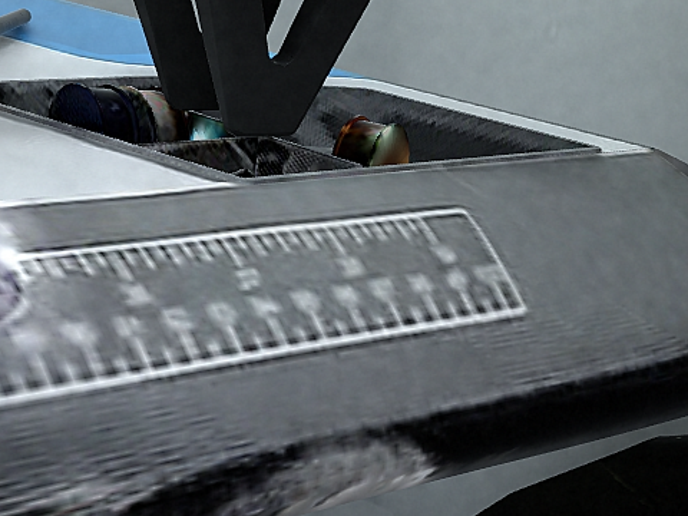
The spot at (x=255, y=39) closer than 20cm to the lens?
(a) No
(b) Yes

(a) No

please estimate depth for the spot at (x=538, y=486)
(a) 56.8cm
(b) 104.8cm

(a) 56.8cm

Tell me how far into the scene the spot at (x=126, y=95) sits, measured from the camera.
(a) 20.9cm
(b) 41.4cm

(b) 41.4cm

